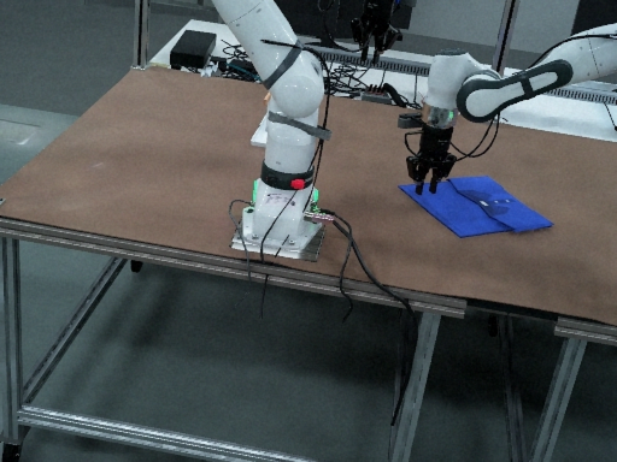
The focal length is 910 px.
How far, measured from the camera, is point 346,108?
2.920 m

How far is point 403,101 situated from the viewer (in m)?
3.013

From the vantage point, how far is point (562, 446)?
2712 mm

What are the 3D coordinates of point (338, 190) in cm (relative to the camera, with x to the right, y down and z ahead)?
(7.6, -10.4, 234.4)

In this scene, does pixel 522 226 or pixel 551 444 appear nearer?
pixel 551 444

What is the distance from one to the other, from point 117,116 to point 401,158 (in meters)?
0.826

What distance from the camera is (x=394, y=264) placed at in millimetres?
2028

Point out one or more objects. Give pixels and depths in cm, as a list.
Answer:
- blue folded fabric (479, 205): 235.5 cm

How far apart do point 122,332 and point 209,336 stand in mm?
281

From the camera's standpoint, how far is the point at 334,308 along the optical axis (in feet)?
10.661

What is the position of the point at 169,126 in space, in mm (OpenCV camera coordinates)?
(-397, -297, 2594)

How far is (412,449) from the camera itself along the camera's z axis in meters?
2.618

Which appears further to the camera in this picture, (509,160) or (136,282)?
(136,282)

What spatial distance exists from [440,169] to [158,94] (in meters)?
1.009

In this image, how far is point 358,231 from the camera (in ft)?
7.053

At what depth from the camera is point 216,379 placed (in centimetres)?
279.7

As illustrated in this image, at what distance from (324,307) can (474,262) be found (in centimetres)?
122.8

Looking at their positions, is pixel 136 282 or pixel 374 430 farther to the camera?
pixel 136 282
